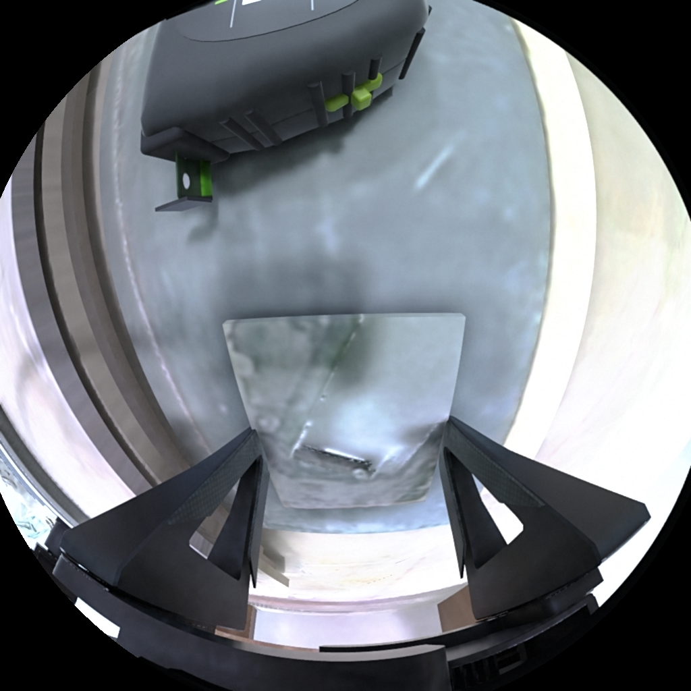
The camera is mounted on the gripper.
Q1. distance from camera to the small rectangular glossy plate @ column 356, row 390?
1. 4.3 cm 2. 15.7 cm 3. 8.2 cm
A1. 3. 8.2 cm

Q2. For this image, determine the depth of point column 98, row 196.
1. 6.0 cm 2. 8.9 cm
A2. 1. 6.0 cm

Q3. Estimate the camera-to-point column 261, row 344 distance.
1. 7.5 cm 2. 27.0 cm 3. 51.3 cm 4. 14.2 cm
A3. 1. 7.5 cm

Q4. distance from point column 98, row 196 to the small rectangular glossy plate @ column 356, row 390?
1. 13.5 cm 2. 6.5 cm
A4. 1. 13.5 cm

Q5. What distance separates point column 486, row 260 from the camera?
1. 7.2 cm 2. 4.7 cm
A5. 1. 7.2 cm

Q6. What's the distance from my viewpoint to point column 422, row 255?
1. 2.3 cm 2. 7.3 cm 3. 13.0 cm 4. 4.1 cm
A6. 2. 7.3 cm

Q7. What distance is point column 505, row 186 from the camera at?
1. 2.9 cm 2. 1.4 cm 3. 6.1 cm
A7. 3. 6.1 cm

